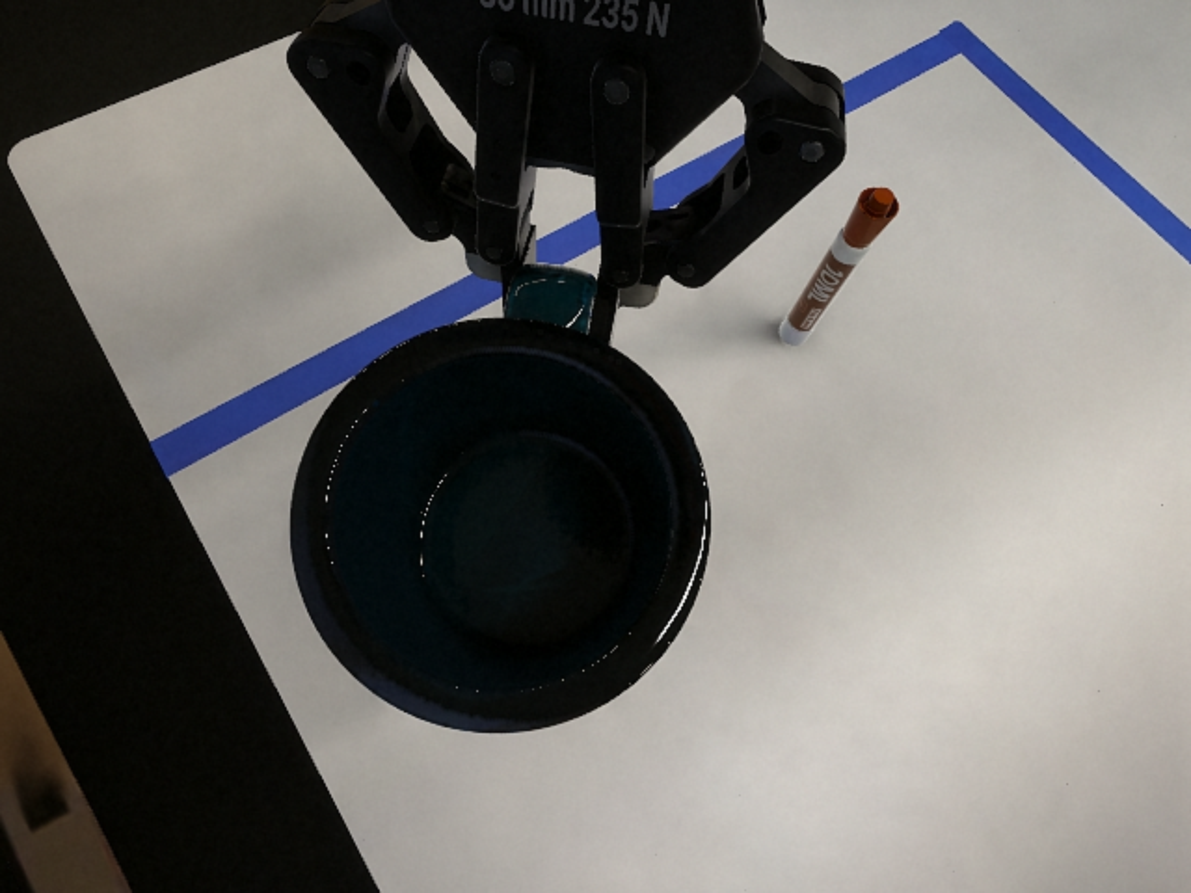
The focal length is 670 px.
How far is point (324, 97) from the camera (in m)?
0.164
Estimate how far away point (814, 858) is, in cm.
31.1
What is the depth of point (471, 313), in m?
0.401
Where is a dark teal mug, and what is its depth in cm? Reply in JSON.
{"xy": [475, 557], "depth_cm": 24.0}
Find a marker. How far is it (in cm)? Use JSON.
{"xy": [806, 320], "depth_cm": 37.9}
